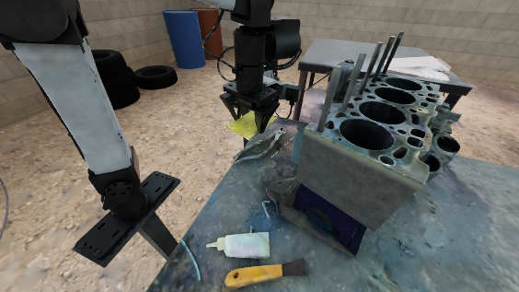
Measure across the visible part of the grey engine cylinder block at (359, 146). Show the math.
Actual size ≈ 44.4 cm
Edges: (285, 219), (426, 82)
Size in pixels = √((426 - 285)² + (219 - 82)²) = 197 px
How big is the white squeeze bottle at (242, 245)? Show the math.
Actual size ≈ 9.0 cm
Edges: (223, 245), (268, 245)
Size in pixels = 268 - 223 = 45 px
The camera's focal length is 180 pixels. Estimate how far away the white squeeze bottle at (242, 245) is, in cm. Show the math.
Distance = focal length × actual size / size in pixels = 180 × 9.0 / 45 = 36.0 cm
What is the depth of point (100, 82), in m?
0.252
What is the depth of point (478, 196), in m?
0.472
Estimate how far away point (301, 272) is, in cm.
32.9
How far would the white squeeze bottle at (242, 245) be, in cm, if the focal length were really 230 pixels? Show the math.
Distance = focal length × actual size / size in pixels = 230 × 9.0 / 45 = 46.0 cm
